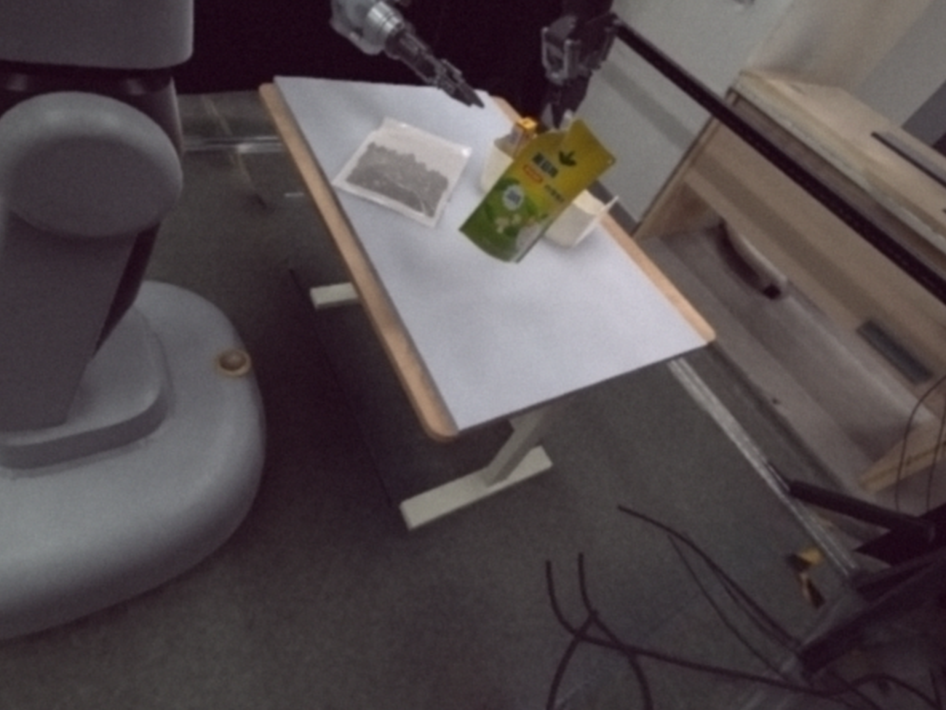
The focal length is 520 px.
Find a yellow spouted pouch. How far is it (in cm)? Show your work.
Location: (526, 200)
Opposite edges: (479, 248), (591, 132)
Span in the image = √((591 - 479)² + (248 - 132)²) = 161 px
Real span ≈ 20.7 cm
Depth = focal length · real span / span in the image = 520 · 20.7 / 161 = 66.9 cm
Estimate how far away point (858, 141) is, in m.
1.668
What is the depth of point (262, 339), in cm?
131.7
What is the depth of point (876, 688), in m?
1.237
